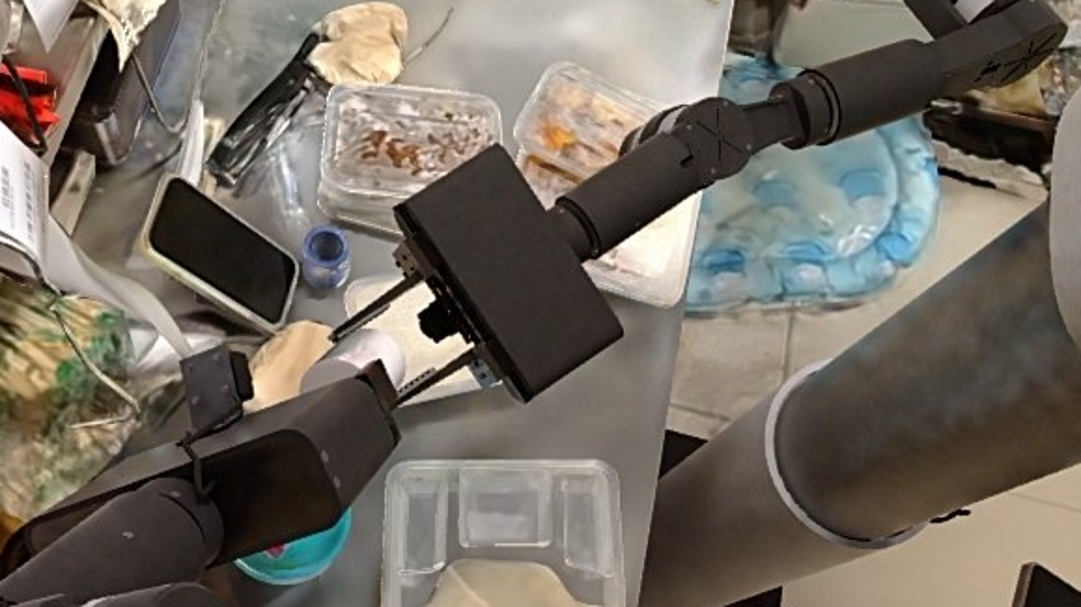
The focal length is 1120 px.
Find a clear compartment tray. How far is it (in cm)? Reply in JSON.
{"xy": [449, 527], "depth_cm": 97.0}
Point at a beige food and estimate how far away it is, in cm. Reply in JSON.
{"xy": [463, 598], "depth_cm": 92.9}
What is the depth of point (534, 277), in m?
0.69
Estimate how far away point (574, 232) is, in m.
0.71
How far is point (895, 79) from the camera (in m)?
0.85
